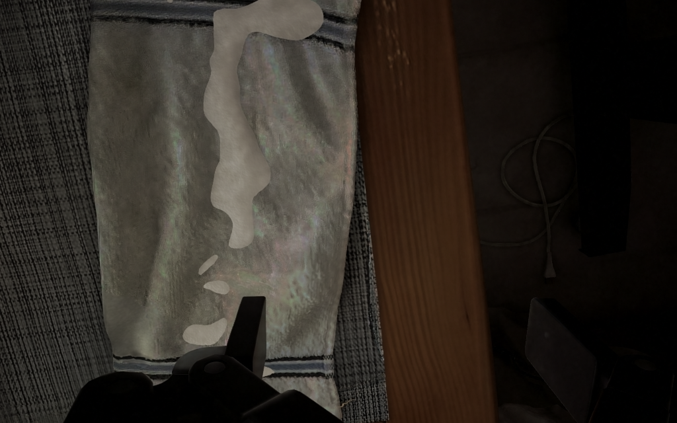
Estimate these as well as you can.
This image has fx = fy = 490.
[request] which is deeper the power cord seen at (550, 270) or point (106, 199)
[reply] the power cord seen at (550, 270)
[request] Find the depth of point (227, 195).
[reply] ~30.4 cm
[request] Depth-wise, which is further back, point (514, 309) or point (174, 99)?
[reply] point (514, 309)
